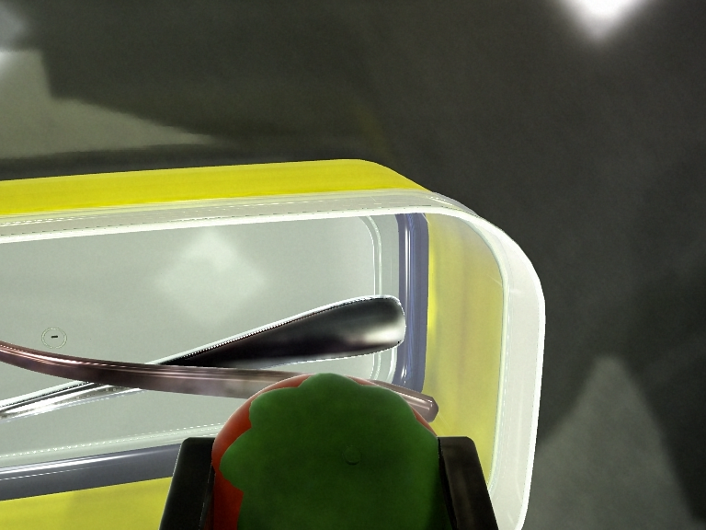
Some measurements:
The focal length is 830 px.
Estimate the true distance between the silver fork located at (381, 313) and the spot at (301, 431). Answer: 0.114 m.
what is distance of the silver fork located at (381, 313) to the camera Answer: 0.250 m.
Please tell me the depth of the spot at (227, 61) as seen from the camera. Answer: 0.218 m.
what depth is the spot at (221, 11) at Answer: 0.212 m.
From where the camera stands, is the spot at (406, 409) or the spot at (597, 460) closer? Answer: The spot at (406, 409).
How far does the spot at (146, 81) lie from the point of view of this shot? Answer: 0.215 m.
Depth reading at the spot at (301, 431)? Answer: 0.137 m.
